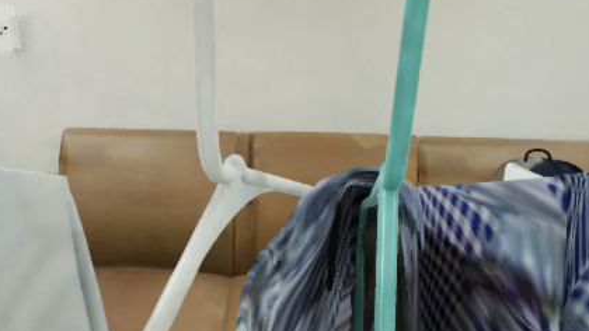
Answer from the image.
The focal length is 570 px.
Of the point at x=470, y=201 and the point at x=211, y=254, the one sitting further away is the point at x=211, y=254.
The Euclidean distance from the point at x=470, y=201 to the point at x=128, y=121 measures 5.9 ft.
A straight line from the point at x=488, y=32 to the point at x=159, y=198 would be 3.9 ft long.
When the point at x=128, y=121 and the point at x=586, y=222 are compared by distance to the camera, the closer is the point at x=586, y=222.
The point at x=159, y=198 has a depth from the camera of 5.9 ft.
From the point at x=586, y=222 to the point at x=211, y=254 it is 5.5 ft.
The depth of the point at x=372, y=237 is 1.4 ft.
